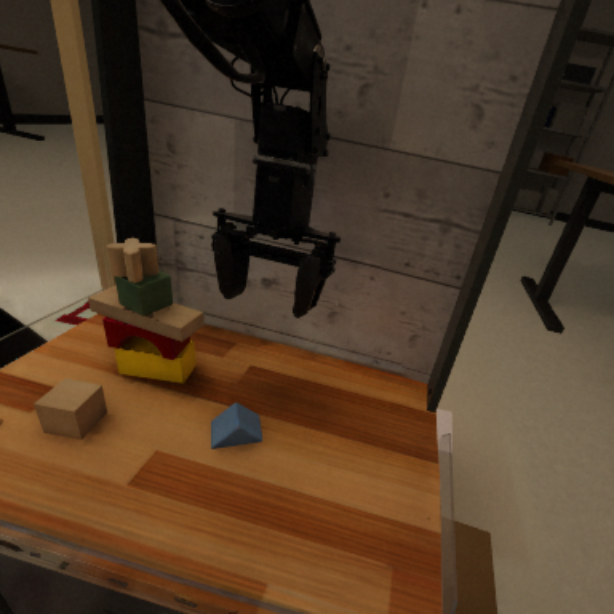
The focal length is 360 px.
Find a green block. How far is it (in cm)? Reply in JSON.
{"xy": [152, 293], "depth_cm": 29.3}
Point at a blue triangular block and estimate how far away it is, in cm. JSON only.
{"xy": [231, 424], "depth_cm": 29.0}
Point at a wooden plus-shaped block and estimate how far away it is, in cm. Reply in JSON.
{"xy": [141, 264], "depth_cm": 28.5}
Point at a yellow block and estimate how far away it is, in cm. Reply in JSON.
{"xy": [138, 349], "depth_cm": 32.5}
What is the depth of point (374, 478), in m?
0.288
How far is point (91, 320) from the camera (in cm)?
39.8
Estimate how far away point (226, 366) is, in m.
0.371
